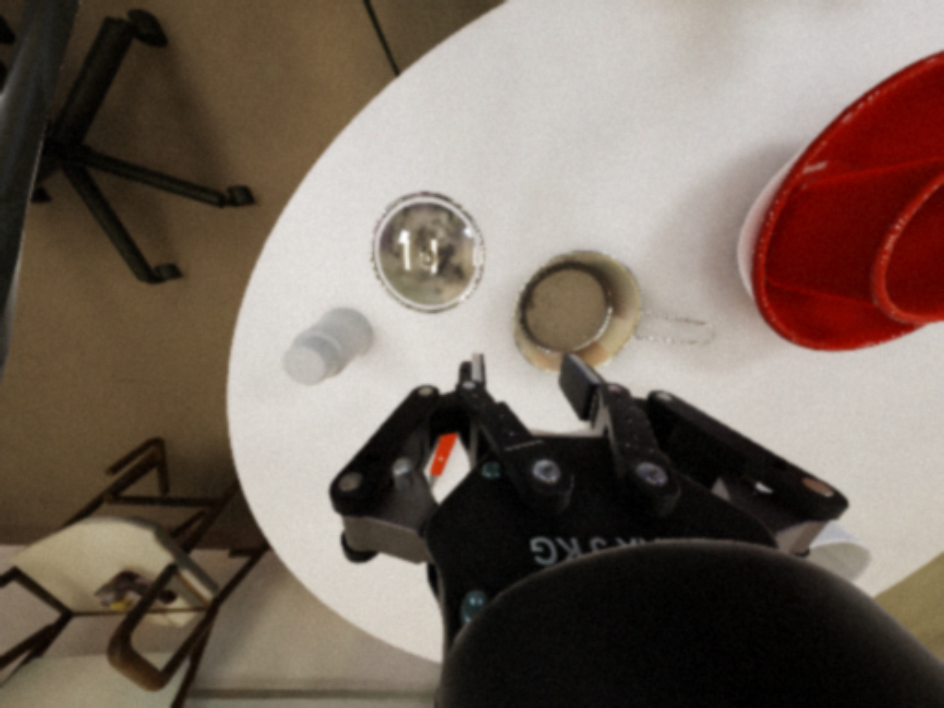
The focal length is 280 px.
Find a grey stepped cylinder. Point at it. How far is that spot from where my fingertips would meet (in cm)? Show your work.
Where the fingertips would meet: pixel (522, 366), depth ~ 17.1 cm
Grey stepped cylinder: pixel (327, 356), depth ~ 18.5 cm
Forward = object depth - fingertip depth = 18.5 - 17.1 = 1.4 cm
Right of the fingertips ~ -12.6 cm
Down from the fingertips ~ -0.6 cm
Straight-line distance = sqrt(forward**2 + right**2 + down**2) = sqrt(1.4**2 + (-12.6)**2 + (-0.6)**2) = 12.7 cm
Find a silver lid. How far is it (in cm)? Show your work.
Position in the image: (413, 264)
Edge pixels: (427, 202), (427, 305)
Size in the image = 305 - 202 = 103 px
Real size ~ 7.7 cm
Distance = focal length * real size / size in the image = 280 * 7.7 / 103 = 20.9 cm
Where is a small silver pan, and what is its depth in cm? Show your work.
Position in the image: (574, 316)
Edge pixels: (595, 251), (619, 355)
Size in the image = sqrt((619 - 595)**2 + (355 - 251)**2) = 107 px
Real size ~ 8.6 cm
Distance = focal length * real size / size in the image = 280 * 8.6 / 107 = 22.5 cm
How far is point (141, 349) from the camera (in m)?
1.020
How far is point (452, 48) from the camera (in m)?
0.176
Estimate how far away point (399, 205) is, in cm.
20.9
